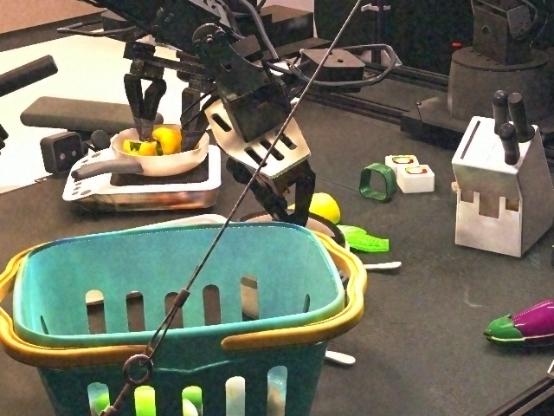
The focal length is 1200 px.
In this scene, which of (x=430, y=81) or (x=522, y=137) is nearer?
(x=522, y=137)

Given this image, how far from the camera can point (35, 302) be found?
939 millimetres

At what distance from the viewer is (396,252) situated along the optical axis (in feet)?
4.126

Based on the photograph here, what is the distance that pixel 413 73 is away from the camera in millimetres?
1819

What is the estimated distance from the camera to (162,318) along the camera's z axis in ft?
3.296

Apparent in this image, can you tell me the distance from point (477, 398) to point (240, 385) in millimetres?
199

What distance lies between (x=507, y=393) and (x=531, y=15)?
845 millimetres

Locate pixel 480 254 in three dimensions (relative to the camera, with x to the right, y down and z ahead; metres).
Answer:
(0.211, 0.048, 1.248)

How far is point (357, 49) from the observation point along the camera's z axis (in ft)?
3.589

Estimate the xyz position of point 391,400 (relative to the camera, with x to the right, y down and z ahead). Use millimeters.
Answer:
(94, 158, 987)

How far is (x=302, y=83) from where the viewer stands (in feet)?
3.450

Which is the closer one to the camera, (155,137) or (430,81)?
(155,137)

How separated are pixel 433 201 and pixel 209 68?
1.550ft

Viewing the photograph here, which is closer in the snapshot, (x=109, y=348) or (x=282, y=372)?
(x=109, y=348)

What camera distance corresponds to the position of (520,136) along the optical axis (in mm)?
1196

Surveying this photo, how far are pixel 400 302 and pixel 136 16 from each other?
0.384 metres

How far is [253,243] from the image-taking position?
1.004 metres
